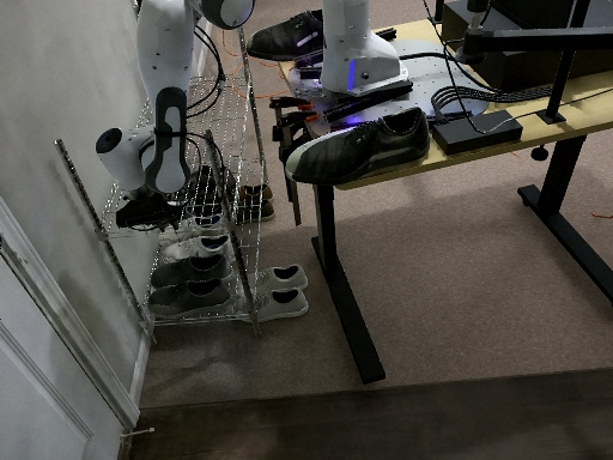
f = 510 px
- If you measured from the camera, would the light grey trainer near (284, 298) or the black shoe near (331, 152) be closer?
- the black shoe
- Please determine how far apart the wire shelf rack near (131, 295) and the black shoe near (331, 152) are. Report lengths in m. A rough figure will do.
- approx. 1.0 m
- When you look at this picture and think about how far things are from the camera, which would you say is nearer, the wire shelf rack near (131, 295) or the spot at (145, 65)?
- the spot at (145, 65)
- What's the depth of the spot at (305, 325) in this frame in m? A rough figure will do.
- approx. 1.9 m
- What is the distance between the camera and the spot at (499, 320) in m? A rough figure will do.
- approx. 1.9 m
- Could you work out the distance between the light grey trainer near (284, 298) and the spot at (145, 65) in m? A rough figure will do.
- approx. 1.1 m
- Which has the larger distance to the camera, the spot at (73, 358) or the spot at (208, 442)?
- the spot at (208, 442)
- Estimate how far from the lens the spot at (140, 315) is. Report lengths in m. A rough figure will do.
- approx. 1.8 m
